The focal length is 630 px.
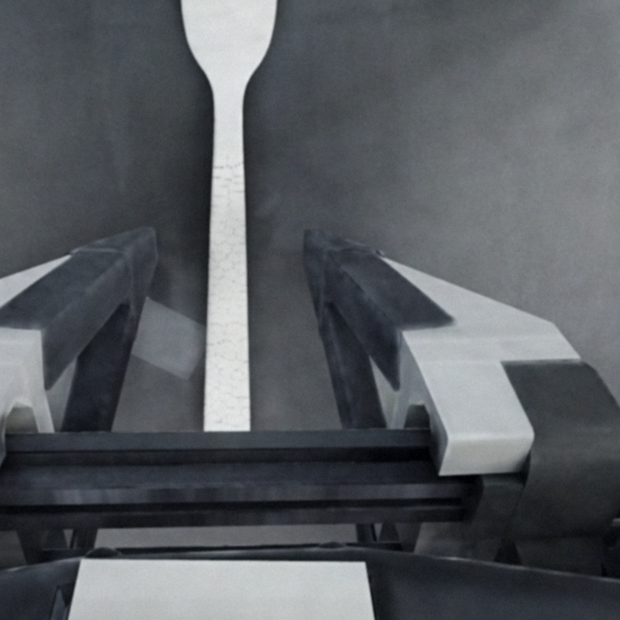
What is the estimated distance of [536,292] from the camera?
0.210 m

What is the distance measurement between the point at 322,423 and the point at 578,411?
135mm

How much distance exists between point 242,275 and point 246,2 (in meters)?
0.078

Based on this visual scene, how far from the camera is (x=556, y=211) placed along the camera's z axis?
20.2 cm

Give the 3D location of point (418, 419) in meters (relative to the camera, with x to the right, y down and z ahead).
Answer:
(0.016, 0.017, 0.099)

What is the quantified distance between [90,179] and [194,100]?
39mm

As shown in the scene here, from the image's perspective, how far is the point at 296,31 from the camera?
0.176 meters

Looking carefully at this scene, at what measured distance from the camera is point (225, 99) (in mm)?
172

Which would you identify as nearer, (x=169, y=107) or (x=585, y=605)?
(x=585, y=605)

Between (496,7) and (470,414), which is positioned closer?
(470,414)

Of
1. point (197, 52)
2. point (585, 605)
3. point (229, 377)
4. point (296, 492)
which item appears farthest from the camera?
point (229, 377)

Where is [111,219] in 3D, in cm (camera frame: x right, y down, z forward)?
(-6.0, -2.7, 18.7)

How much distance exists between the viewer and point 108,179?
0.183 meters

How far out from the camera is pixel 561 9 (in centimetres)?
18.3

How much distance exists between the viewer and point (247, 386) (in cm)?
20.5

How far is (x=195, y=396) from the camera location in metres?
0.208

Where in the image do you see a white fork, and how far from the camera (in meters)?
(233, 54), 0.173 meters

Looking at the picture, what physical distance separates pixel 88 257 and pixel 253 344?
0.279ft
